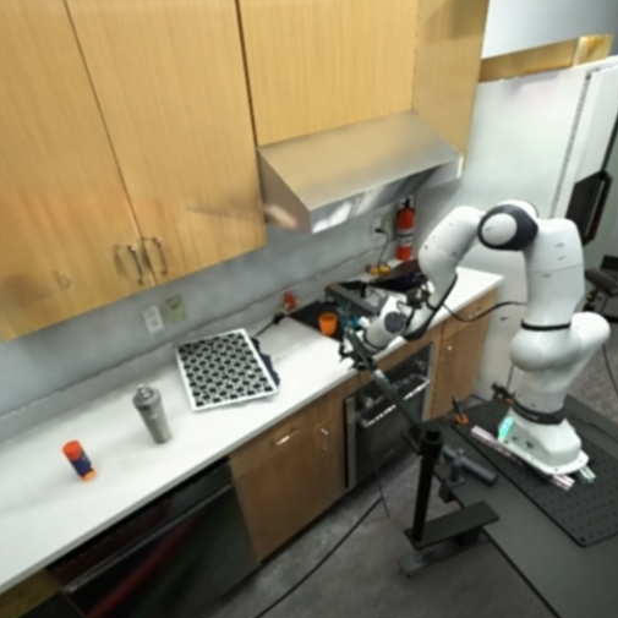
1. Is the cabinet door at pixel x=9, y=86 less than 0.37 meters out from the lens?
no
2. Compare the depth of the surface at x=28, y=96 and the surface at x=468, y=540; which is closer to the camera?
surface at x=28, y=96
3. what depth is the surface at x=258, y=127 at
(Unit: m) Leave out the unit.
1.23
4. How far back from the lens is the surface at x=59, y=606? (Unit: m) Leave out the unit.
1.39
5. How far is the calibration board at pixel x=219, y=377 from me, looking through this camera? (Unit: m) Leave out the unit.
1.40
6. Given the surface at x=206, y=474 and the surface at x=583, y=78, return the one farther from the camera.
surface at x=583, y=78
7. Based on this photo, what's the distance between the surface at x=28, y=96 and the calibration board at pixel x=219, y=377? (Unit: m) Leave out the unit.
0.99
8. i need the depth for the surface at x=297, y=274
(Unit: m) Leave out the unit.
2.00
